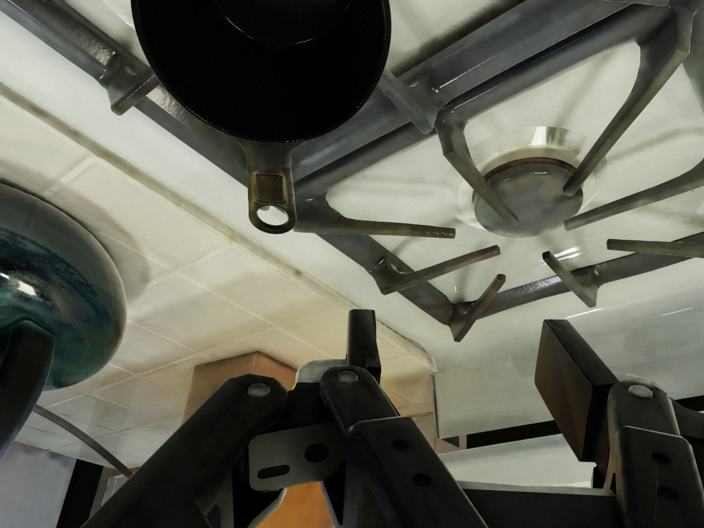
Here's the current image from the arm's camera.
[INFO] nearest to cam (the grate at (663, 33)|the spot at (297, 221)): grate at (663, 33)
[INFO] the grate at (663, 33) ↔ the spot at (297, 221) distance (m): 0.220
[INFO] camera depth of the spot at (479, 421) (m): 0.534
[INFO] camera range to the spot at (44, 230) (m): 0.367
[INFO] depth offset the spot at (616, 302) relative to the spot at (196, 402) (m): -0.096
